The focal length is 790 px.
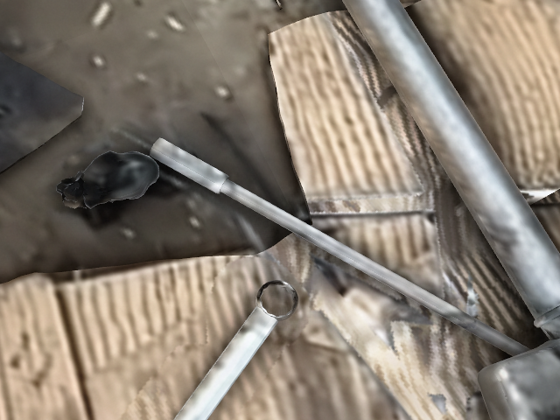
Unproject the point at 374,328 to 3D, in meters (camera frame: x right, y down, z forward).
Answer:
(0.046, 0.057, 0.383)

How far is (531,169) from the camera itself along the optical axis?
0.409 m

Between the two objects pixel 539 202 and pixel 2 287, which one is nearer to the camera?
pixel 2 287

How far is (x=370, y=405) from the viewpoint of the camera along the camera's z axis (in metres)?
0.369

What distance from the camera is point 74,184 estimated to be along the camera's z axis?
37.4cm

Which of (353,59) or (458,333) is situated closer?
(458,333)

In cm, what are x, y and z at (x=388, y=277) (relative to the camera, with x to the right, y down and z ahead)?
(5.2, 3.2, 38.1)

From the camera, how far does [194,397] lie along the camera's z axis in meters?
0.351

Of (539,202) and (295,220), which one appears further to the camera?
(539,202)

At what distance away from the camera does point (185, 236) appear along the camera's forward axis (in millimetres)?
392

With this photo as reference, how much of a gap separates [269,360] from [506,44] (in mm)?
203

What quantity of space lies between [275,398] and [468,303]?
4.14 inches

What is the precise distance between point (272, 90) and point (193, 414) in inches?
6.88

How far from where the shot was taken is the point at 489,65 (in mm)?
414

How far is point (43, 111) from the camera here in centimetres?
40.4

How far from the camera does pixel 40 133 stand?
0.399 metres

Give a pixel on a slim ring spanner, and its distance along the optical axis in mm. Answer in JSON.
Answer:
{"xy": [260, 328], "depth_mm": 369}
